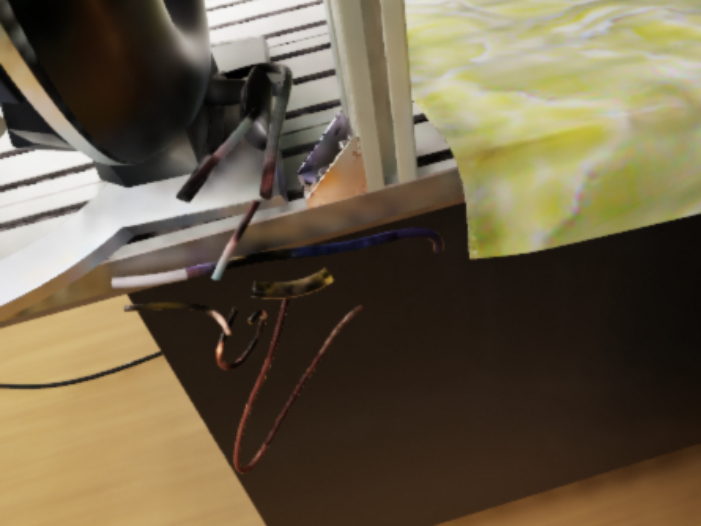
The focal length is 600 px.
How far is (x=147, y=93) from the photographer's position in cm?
25.5

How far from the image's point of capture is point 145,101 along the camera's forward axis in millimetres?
257

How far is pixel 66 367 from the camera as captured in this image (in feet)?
4.035

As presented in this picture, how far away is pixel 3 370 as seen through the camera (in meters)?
1.245

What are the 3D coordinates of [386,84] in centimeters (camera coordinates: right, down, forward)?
(1.7, -8.5, 28.7)

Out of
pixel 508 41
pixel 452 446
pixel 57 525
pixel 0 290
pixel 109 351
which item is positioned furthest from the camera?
pixel 109 351

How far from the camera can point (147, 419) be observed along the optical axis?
3.669ft

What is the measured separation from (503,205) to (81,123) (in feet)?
0.690

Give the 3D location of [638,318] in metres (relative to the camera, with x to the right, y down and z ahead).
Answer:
(0.279, 0.054, 0.585)

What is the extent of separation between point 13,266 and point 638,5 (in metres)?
0.428

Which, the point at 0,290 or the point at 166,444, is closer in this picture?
the point at 0,290

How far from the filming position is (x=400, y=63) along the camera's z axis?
27.3cm

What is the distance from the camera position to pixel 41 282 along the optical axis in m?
0.286

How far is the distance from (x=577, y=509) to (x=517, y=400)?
39.4 cm

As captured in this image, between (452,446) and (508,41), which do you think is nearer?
(508,41)

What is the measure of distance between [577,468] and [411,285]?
49.8 cm

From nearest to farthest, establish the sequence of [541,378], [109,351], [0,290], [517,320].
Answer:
[0,290], [517,320], [541,378], [109,351]

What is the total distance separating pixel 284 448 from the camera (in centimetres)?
58.6

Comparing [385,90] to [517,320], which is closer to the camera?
[385,90]

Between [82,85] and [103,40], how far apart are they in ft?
0.065

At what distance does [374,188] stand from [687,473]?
87.4cm

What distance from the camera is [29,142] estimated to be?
27.9 cm

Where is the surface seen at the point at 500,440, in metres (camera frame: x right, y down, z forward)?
(0.172, 0.204, 0.692)
